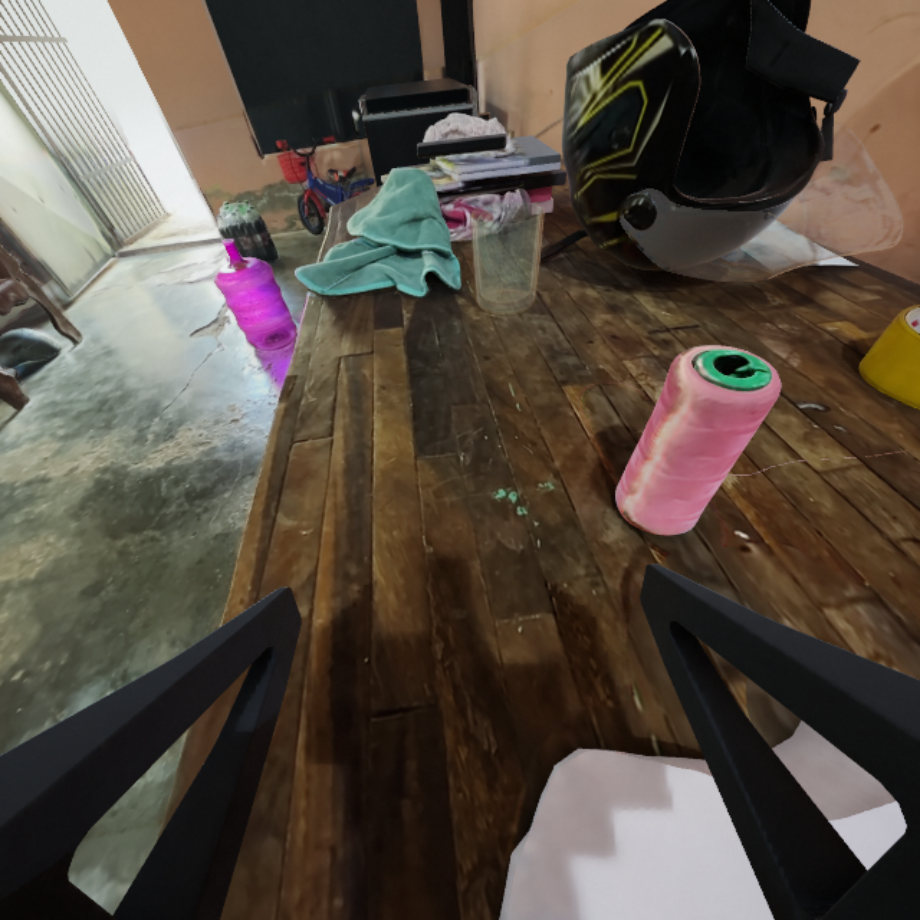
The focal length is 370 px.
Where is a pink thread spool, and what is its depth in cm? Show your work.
Pixel: (687, 472)
Endpoints: (631, 523), (744, 350)
Apparent span = √((744 − 631)² + (523 − 350)²) = 207 px
Actual span ≈ 11.4 cm
Depth = focal length × actual span ÷ apparent span = 370 × 11.4 ÷ 207 = 20.4 cm
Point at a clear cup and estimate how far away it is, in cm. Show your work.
Pixel: (503, 283)
Endpoints: (473, 257), (540, 257)
Apparent span = 540 − 473 = 67 px
Actual span ≈ 7.5 cm
Depth = focal length × actual span ÷ apparent span = 370 × 7.5 ÷ 67 = 41.4 cm
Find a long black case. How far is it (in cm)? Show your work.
Pixel: (457, 144)
Endpoints: (416, 151), (507, 140)
Apparent span = √((507 − 416)² + (151 − 140)²) = 92 px
Actual span ≈ 15.6 cm
Depth = focal length × actual span ÷ apparent span = 370 × 15.6 ÷ 92 = 62.7 cm
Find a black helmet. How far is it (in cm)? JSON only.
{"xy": [670, 154], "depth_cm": 32.8}
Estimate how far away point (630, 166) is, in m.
0.345
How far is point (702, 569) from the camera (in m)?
0.226
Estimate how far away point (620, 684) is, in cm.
19.0
